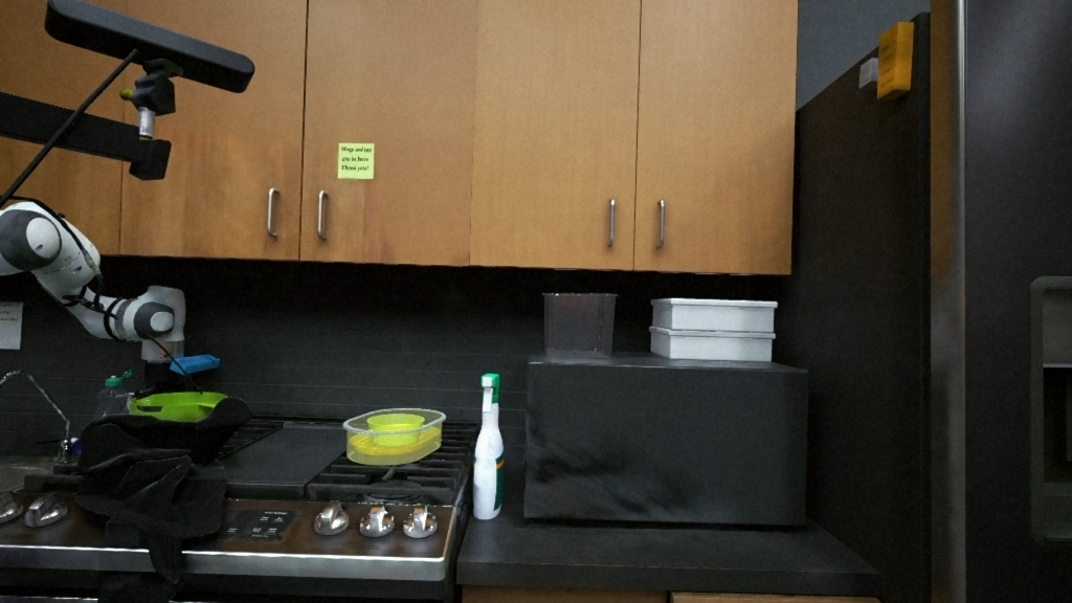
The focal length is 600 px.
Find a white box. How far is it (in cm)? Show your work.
Pixel: (689, 318)
Edges: (653, 313), (773, 317)
Size in the image = sqrt((773 - 653)^2 + (317 - 313)^2) = 120 px
Real size ≈ 28.0 cm
Distance from the camera = focal length * real size / size in the image = 600 * 28.0 / 120 = 140.0 cm
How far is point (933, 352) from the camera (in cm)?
86.2
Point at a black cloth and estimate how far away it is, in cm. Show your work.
Pixel: (126, 484)
Edges: (75, 499), (222, 499)
Size in the image = 222 - 75 = 147 px
Real size ≈ 24.1 cm
Distance from the camera = focal length * real size / size in the image = 600 * 24.1 / 147 = 98.4 cm
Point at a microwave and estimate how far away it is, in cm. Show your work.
Pixel: (717, 440)
Edges: (525, 433), (806, 442)
Size in the image = sqrt((806 - 525)^2 + (442 - 433)^2) = 281 px
Real size ≈ 53.9 cm
Distance from the camera = focal length * real size / size in the image = 600 * 53.9 / 281 = 115.1 cm
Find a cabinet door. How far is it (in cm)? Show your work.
Pixel: (393, 62)
Edges: (304, 128), (472, 133)
Size in the image = sqrt((472 - 304)^2 + (133 - 128)^2) = 168 px
Real size ≈ 36.5 cm
Distance from the camera = focal length * real size / size in the image = 600 * 36.5 / 168 = 130.4 cm
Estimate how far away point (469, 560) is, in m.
0.992
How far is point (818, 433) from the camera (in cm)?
122.6
